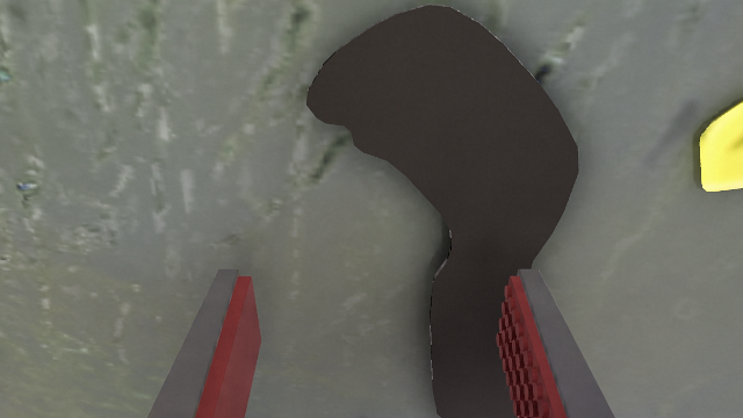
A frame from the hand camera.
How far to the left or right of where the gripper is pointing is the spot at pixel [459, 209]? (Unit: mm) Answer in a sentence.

For the fingers to line up with the spot at pixel [459, 209], the hand should shift 21 mm to the right.

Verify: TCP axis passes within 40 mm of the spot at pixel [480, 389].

no

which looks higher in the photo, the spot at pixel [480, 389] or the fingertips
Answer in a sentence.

In the photo, the fingertips appear higher than the spot at pixel [480, 389].

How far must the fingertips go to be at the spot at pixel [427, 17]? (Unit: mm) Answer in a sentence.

Right now, the spot at pixel [427, 17] is 67 mm from the gripper tips.

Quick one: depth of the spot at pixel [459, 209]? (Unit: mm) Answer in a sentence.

The spot at pixel [459, 209] is at a depth of 148 mm.

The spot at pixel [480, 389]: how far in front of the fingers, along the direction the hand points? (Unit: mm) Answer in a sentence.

In the gripper's forward direction, the gap from the tips to the spot at pixel [480, 389] measures 25 mm.

